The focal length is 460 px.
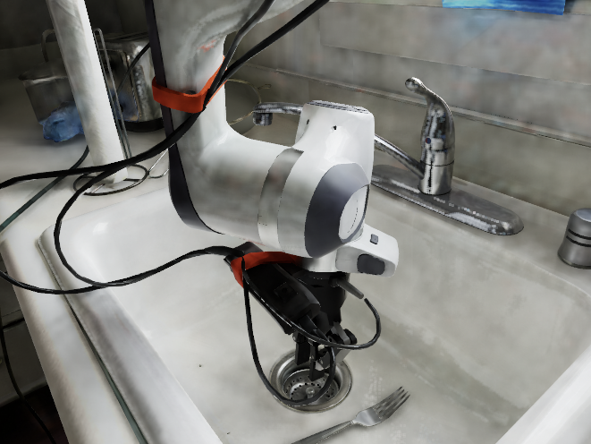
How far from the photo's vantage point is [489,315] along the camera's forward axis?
561 mm

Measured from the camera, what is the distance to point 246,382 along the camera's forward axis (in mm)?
638

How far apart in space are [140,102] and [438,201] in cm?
67.4

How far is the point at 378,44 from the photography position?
778mm

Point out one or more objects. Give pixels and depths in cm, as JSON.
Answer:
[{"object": "paper towel holder", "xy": [79, 73], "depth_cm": 69.4}, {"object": "faucet", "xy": [455, 200], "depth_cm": 62.0}]

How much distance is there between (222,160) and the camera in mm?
407

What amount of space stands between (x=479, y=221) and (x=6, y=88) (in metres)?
1.54

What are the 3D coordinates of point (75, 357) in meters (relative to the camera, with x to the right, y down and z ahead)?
(-0.214, 0.132, 0.442)

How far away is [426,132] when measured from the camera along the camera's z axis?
59.5 cm

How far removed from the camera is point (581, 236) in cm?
48.6

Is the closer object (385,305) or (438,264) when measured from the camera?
(438,264)

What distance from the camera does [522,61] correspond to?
23.68 inches

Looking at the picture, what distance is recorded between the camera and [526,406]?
54.2cm

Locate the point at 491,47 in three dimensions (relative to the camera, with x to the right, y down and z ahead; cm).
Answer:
(26.6, -23.6, 62.8)

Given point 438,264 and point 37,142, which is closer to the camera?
point 438,264

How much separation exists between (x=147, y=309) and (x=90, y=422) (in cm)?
34.8

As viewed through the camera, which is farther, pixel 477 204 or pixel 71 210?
pixel 71 210

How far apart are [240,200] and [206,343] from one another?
0.39 m
